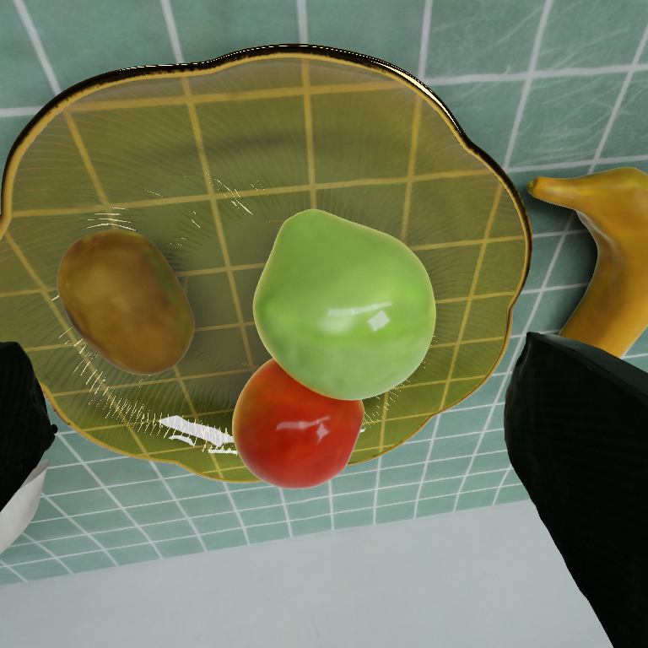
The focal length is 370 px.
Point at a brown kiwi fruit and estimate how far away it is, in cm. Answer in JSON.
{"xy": [97, 283], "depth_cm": 14.1}
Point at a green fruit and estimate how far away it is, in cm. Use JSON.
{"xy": [333, 275], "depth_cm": 13.3}
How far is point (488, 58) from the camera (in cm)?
15.2
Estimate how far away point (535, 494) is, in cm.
6.6
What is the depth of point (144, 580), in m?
0.403
